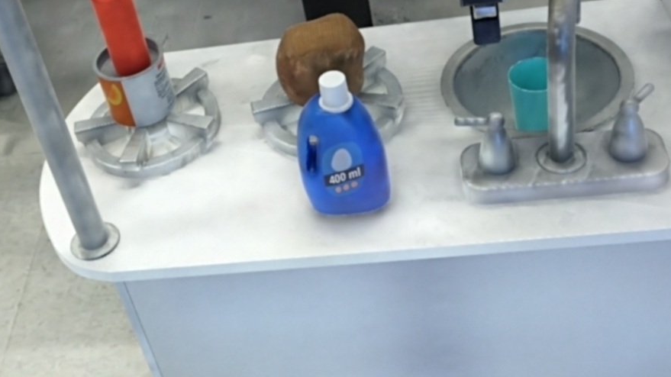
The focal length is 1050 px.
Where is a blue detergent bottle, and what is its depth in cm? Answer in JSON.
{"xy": [343, 140], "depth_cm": 80.6}
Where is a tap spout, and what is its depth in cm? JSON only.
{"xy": [560, 12], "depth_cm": 75.6}
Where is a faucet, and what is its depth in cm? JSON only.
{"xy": [524, 185], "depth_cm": 82.1}
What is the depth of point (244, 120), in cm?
98.1
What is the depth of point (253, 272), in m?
0.862
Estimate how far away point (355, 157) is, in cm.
81.3
